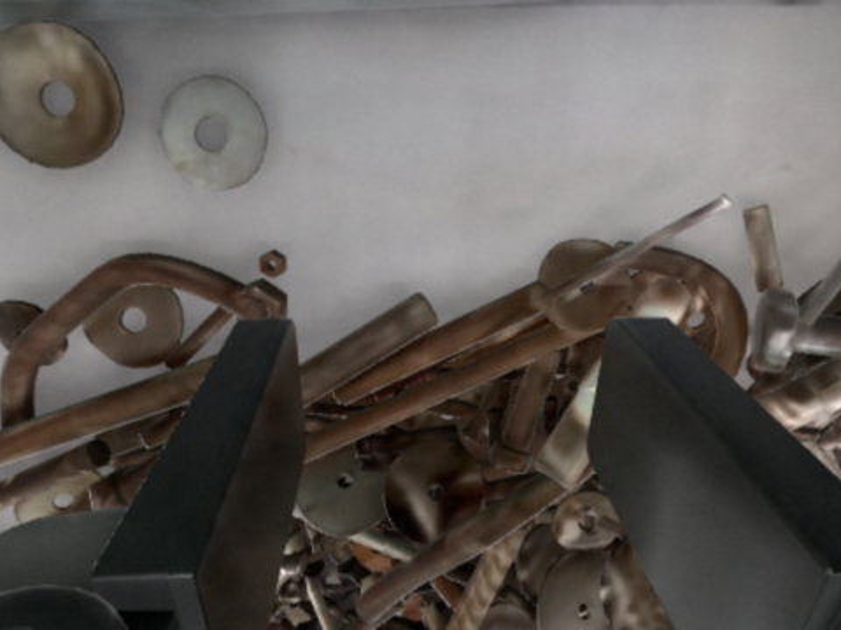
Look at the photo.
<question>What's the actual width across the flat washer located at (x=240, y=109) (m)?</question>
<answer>0.028m</answer>
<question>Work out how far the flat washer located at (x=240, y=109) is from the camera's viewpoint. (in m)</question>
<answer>0.136m</answer>
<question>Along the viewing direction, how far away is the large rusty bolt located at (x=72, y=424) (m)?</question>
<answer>0.141m</answer>
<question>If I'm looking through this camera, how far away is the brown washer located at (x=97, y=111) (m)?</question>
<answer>0.135m</answer>
